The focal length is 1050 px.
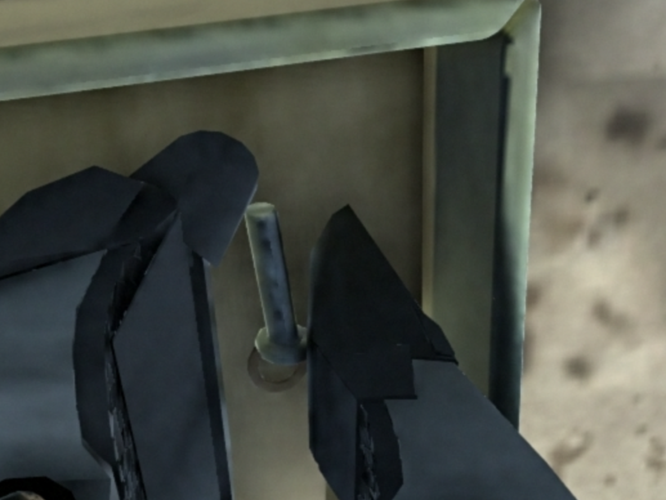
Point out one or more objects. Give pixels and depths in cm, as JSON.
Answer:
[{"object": "ring", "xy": [269, 388], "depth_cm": 15.8}, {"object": "metal fastener", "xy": [275, 281], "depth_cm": 12.7}]

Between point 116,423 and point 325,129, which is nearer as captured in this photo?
point 116,423

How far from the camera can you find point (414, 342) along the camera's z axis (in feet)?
0.36

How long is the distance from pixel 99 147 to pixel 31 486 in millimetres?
69

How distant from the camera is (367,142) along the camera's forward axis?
0.489 feet

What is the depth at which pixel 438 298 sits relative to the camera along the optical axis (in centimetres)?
15.3

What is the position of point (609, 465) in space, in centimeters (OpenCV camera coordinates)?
(5.0, 3.9, 19.0)

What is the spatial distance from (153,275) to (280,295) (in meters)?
0.04

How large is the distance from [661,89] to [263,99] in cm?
6.4

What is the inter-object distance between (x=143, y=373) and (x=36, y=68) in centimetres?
3.6

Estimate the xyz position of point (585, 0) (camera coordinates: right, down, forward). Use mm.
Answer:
(37, -37, 156)

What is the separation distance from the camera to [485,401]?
0.10 meters

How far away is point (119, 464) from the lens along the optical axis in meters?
0.09

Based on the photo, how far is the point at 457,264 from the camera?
5.66 inches

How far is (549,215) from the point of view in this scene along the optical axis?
168 mm

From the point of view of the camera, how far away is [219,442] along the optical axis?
0.12 m

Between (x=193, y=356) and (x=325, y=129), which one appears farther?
(x=325, y=129)

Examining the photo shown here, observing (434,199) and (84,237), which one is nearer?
(84,237)
